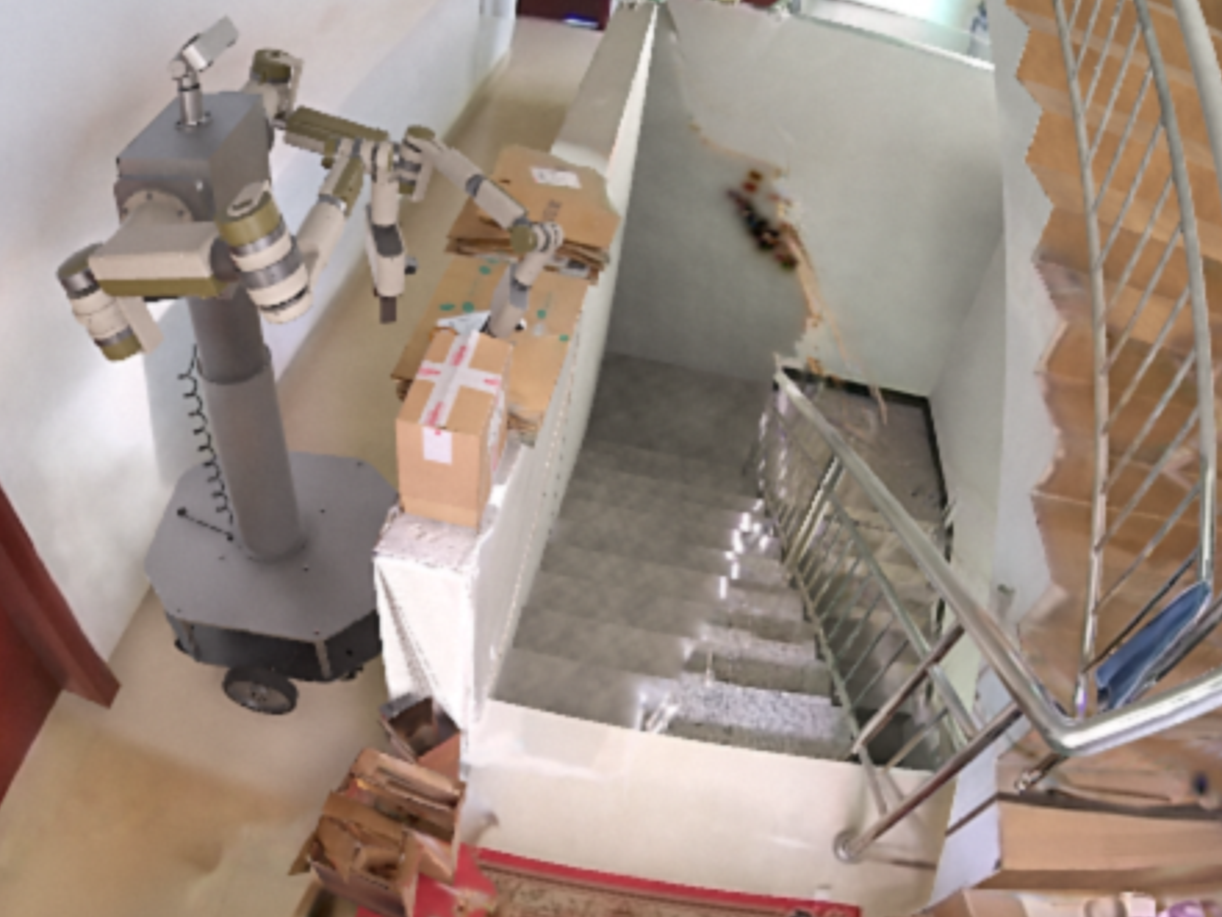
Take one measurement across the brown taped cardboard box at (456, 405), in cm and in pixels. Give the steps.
Actual size ≈ 34.5 cm
Edge pixels: (433, 518), (473, 329)
Size in pixels = √((473 - 433)² + (518 - 329)²) = 193 px
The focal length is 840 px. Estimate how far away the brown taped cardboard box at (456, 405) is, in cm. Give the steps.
Depth = focal length × actual size / size in pixels = 840 × 34.5 / 193 = 150.2 cm
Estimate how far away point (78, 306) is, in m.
1.030
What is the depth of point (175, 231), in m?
0.945
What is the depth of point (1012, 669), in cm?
129.0
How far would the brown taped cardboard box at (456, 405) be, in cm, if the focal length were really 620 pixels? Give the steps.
Depth = focal length × actual size / size in pixels = 620 × 34.5 / 193 = 110.8 cm
